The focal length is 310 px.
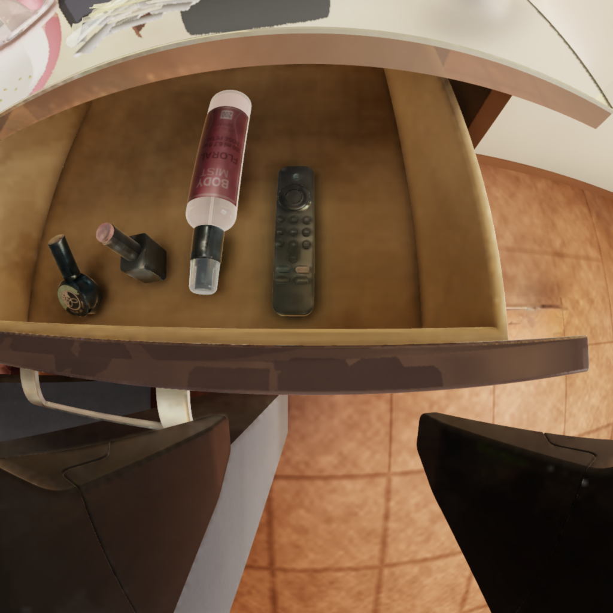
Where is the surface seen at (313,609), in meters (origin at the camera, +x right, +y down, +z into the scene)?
(0.024, 1.067, 0.733)

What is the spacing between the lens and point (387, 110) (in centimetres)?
31.4

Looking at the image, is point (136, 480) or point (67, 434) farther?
point (67, 434)

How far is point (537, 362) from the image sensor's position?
0.11 meters

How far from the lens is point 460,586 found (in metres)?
0.73

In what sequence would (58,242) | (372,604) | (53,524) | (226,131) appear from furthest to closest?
(372,604)
(226,131)
(58,242)
(53,524)

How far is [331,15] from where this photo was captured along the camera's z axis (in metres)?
0.11

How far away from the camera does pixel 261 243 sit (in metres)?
0.28

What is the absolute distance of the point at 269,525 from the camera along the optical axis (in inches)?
31.65

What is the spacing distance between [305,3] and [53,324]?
9.32 inches

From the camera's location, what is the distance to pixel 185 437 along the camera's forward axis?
0.164 feet

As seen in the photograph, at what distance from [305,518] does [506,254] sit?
1119 mm

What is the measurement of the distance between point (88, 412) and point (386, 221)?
0.28 metres

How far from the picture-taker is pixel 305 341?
147 mm

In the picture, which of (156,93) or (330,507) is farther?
(330,507)

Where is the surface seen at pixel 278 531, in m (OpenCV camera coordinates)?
(-0.089, 0.706, 0.800)

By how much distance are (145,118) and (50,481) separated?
0.44 metres
